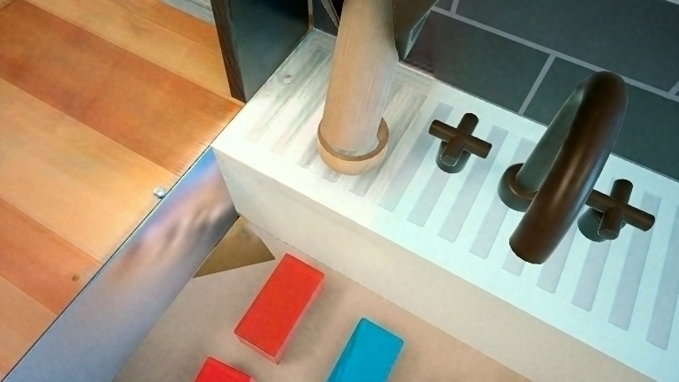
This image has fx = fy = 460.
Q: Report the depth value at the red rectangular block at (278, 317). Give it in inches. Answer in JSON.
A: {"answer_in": 11.2}
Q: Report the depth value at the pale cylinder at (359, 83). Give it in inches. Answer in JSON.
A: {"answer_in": 8.0}
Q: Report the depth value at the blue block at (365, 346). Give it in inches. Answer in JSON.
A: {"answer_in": 10.8}
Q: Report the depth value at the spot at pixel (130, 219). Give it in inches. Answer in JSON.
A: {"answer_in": 9.7}
